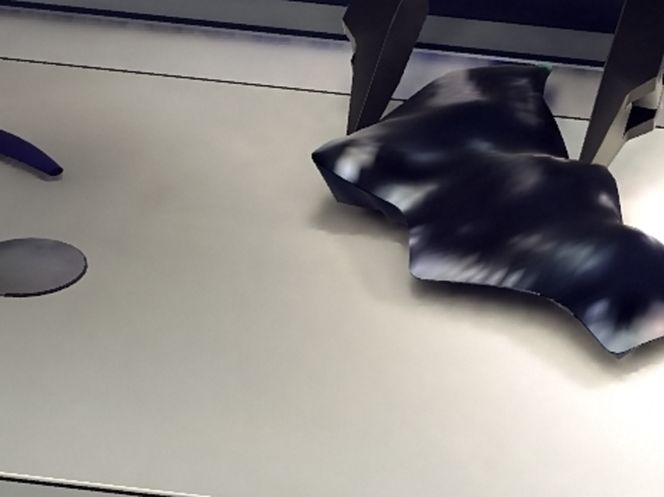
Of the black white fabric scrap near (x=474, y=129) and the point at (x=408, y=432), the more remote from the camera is the black white fabric scrap near (x=474, y=129).
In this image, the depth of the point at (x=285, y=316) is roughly 11.4 inches.
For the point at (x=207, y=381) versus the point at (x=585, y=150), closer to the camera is the point at (x=207, y=381).
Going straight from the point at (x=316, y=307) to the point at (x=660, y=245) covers 2.8 inches.
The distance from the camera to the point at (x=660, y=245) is 11.8 inches.
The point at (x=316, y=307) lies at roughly 11.6 inches from the camera.
